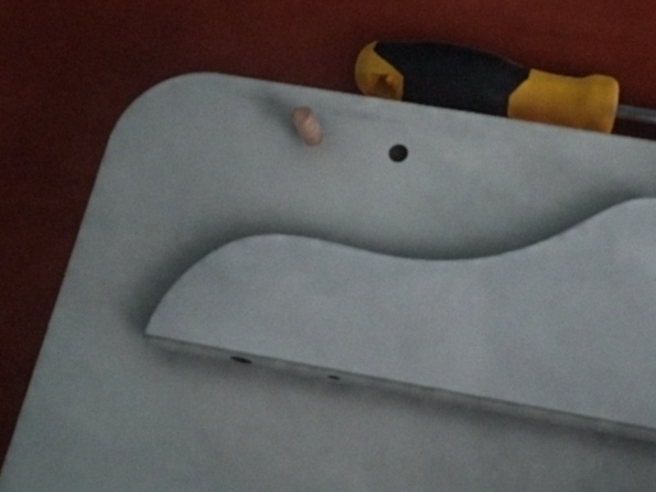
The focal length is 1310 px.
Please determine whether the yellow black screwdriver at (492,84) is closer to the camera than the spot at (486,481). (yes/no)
no
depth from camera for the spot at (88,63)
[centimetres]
61.0 centimeters
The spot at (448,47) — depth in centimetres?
54.7 centimeters
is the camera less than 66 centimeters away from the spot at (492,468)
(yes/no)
yes
